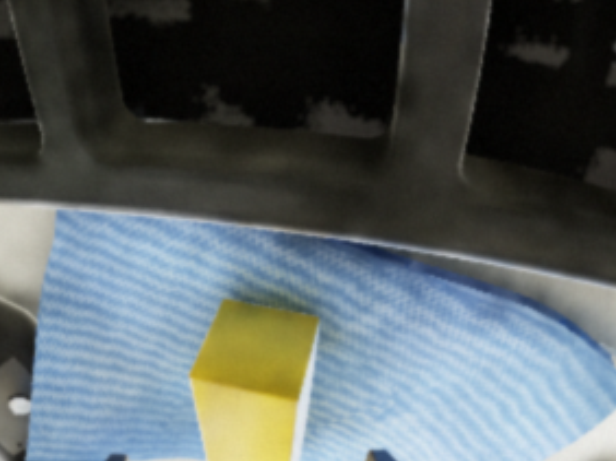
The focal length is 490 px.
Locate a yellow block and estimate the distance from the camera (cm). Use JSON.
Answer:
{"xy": [230, 396], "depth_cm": 10.9}

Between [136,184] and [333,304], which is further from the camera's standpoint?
[333,304]

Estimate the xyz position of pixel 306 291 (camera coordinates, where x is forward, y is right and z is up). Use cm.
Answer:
(12.0, 0.0, -1.5)

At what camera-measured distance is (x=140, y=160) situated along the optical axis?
0.07 m

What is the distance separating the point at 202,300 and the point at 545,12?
0.11 m

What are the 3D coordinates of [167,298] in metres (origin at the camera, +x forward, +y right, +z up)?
(0.134, -0.040, -0.019)

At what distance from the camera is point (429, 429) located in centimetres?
14.6

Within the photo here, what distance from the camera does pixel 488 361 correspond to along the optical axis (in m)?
0.12

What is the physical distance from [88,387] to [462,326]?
4.96 inches

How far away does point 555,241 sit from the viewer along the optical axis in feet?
0.20

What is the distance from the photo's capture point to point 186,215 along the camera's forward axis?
2.71 inches

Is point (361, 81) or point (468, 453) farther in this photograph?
point (468, 453)

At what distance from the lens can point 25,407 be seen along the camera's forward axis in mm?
142

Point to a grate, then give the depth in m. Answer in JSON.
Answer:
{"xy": [413, 182], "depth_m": 0.060}

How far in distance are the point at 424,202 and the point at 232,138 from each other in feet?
0.09

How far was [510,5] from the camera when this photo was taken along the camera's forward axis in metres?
0.08

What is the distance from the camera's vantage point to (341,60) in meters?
0.09

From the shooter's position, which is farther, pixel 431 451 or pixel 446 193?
pixel 431 451

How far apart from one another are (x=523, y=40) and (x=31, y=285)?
0.16 meters
